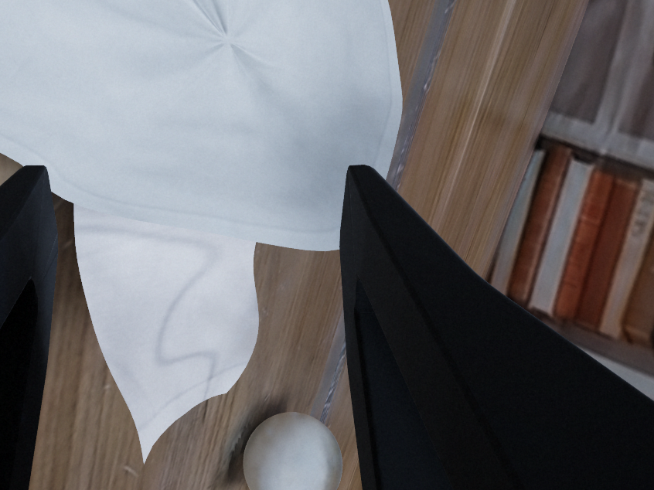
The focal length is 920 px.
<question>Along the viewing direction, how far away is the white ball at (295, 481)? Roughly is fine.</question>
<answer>42 centimeters</answer>
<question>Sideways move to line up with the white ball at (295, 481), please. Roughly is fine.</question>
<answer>Right by 4 centimeters</answer>
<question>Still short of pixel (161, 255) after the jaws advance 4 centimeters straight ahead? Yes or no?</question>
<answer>Yes</answer>
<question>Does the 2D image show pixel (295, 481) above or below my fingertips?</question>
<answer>Below</answer>
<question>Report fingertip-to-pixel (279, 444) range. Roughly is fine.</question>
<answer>33 centimeters</answer>
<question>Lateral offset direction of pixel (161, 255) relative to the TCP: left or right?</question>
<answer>Left</answer>
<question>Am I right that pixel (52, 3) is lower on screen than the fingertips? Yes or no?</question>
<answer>No</answer>
